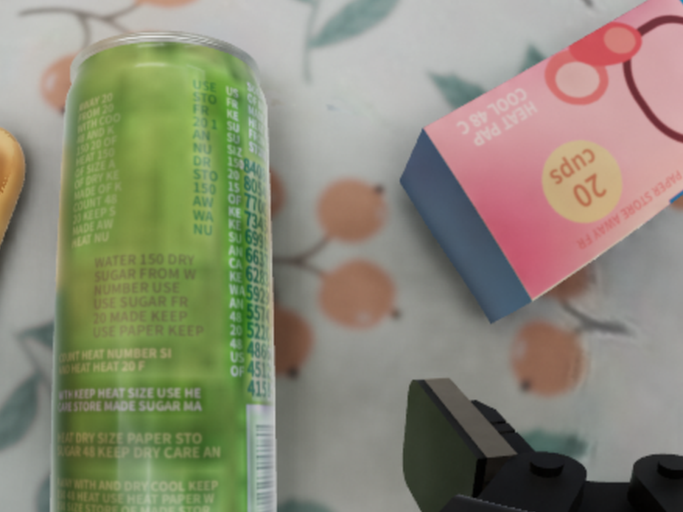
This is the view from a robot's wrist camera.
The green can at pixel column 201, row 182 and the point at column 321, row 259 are 0.061 meters apart.
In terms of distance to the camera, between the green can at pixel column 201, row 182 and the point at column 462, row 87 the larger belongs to the point at column 462, row 87.
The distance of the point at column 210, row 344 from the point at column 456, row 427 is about 0.070 meters.
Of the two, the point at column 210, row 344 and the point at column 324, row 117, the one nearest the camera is the point at column 210, row 344.
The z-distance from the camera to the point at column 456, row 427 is 0.123 meters.
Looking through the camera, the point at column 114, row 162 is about 0.179 meters away.
